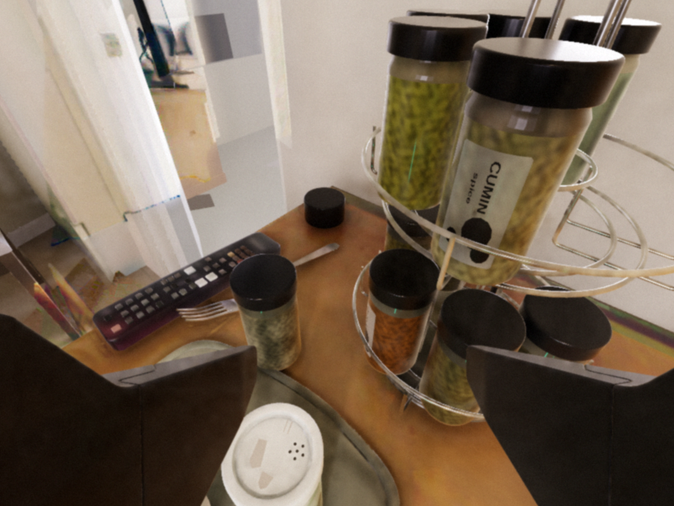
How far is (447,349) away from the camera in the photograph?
0.615 feet

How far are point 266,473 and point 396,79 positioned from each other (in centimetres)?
17.9

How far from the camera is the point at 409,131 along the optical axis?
0.166 metres

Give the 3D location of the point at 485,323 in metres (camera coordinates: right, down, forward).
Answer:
(0.080, 0.038, 0.180)

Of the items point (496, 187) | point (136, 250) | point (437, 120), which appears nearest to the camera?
point (496, 187)

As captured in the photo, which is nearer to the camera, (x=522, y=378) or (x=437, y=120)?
(x=522, y=378)

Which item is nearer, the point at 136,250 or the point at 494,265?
the point at 494,265

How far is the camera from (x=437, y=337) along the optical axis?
0.197m

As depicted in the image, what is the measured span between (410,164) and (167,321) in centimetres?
25.1

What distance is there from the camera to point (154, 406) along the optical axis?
0.056 meters

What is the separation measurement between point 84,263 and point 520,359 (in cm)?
199.5

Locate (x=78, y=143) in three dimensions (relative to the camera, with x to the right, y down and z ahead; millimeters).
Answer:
(-912, -386, 1222)

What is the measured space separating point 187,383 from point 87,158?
1.531m

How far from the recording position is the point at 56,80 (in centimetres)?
109.8

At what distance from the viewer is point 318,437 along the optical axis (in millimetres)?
143

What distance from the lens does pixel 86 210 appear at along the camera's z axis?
1.335 metres

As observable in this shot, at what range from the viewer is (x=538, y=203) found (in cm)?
12.1
